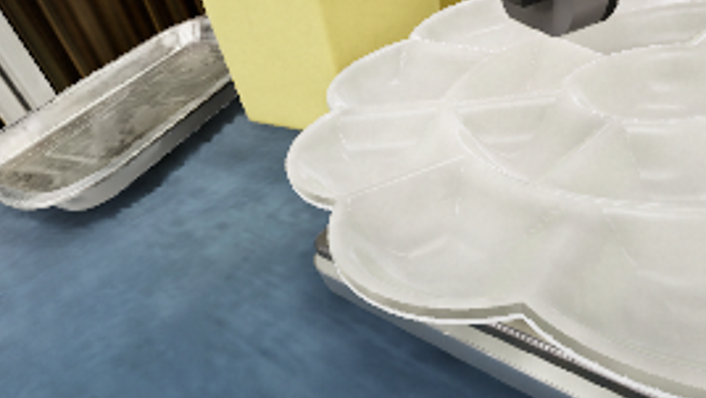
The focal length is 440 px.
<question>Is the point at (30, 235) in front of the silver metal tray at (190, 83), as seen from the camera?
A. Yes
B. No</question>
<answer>A.</answer>
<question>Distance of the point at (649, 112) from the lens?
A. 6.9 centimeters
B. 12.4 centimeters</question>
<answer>B.</answer>
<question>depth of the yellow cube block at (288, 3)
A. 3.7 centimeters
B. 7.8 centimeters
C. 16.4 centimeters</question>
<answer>C.</answer>
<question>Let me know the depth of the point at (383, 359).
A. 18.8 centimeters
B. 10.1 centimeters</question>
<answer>B.</answer>
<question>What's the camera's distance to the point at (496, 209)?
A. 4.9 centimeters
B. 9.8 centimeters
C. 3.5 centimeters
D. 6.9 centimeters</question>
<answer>B.</answer>
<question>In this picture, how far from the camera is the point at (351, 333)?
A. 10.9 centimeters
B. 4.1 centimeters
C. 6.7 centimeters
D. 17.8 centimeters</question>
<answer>A.</answer>
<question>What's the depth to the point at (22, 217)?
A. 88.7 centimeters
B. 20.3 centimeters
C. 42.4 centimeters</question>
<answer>B.</answer>
